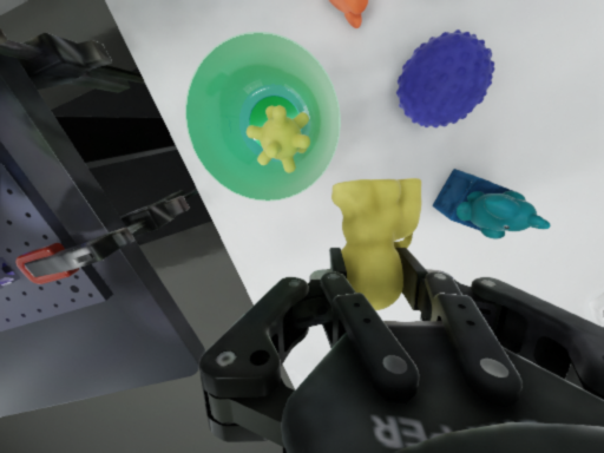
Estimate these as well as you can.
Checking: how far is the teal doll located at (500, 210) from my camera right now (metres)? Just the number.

0.237

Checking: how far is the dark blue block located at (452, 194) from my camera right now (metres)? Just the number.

0.319

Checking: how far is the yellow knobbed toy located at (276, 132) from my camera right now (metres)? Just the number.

0.274

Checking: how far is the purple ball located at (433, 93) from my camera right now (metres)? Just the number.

0.238

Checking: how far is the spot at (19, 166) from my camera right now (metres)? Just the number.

0.253

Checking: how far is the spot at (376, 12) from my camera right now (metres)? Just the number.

0.278

